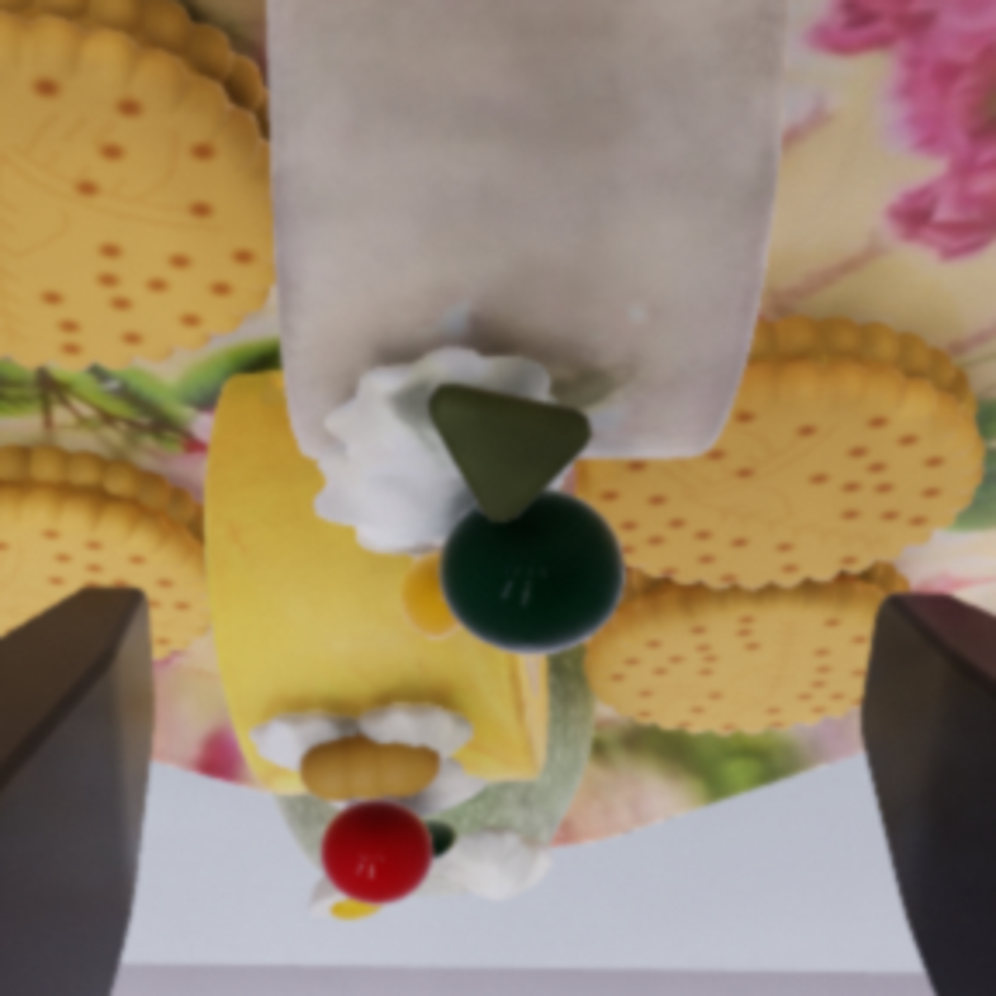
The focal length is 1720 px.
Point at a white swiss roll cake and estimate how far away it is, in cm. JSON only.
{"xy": [478, 288], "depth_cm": 12.0}
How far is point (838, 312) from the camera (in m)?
0.193
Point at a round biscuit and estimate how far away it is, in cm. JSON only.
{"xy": [5, 77], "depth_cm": 14.7}
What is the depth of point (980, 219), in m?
0.178
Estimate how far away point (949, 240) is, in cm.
18.1
